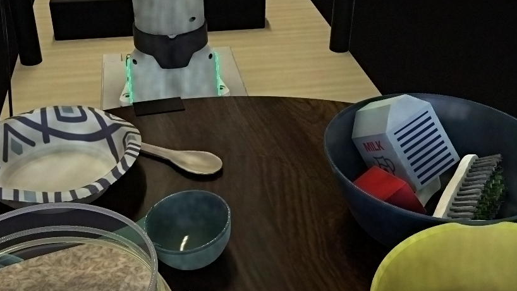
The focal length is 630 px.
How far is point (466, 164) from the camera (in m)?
0.495
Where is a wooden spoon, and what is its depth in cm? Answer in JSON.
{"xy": [189, 158], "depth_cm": 57.1}
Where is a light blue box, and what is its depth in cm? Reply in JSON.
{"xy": [415, 145], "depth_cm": 49.0}
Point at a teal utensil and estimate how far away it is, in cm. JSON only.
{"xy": [176, 229], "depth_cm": 47.9}
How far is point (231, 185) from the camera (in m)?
0.543
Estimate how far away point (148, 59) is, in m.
0.990
